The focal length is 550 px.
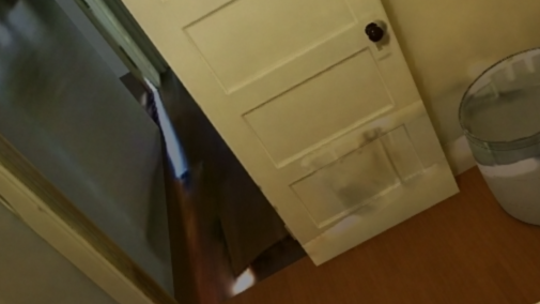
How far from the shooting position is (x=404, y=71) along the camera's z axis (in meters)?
1.94

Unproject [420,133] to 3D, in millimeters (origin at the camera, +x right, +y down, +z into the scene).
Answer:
(592, -73, 2083)

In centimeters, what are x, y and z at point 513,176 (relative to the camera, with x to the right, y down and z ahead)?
(80.9, 7.8, 172.6)

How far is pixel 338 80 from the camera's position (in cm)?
193.4

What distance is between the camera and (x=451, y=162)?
2312 mm

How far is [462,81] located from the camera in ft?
6.99

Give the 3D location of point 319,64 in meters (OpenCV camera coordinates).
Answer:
(0.176, -0.297, 1.883)

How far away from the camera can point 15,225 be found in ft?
7.00

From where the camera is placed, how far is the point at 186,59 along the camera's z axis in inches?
71.60

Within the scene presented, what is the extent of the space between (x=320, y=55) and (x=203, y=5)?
0.41 meters

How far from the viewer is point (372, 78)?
194.6 centimetres

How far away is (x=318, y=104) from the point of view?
6.469 ft

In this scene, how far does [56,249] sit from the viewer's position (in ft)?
7.20

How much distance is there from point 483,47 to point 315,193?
2.854ft
